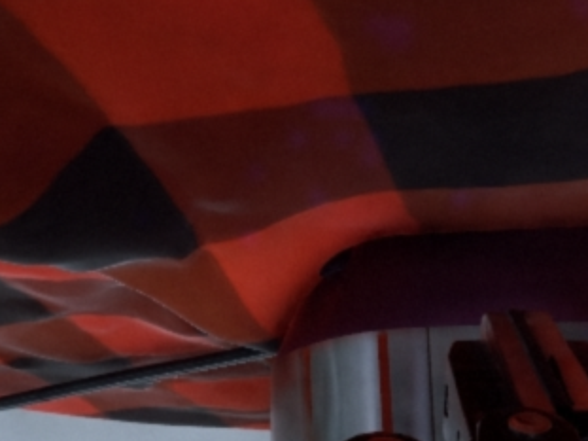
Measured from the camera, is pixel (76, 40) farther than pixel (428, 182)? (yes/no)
no

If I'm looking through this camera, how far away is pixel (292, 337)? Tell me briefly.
Roughly 216 mm.

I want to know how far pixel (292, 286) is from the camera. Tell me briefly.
216 mm, roughly.

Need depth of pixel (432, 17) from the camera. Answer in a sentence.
It's about 137 mm away.

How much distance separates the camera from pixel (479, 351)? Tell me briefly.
About 154 mm from the camera.

